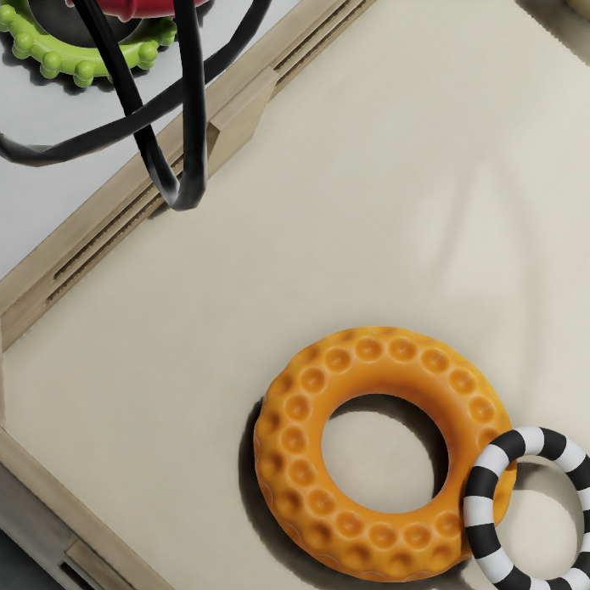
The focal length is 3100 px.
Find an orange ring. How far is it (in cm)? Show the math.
Pixel: (430, 546)
Edge pixels: (338, 571), (413, 331)
Apparent size = sqrt((413 - 338)^2 + (571 - 331)^2) = 251 px
Actual size: about 8.7 cm
Distance from the camera = focal length * actual size / apparent size = 3100 * 8.7 / 251 = 107.5 cm
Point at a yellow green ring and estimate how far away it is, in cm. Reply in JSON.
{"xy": [58, 61], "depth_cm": 107.1}
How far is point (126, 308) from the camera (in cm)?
105.0
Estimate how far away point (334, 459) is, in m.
1.041
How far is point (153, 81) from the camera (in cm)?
108.8
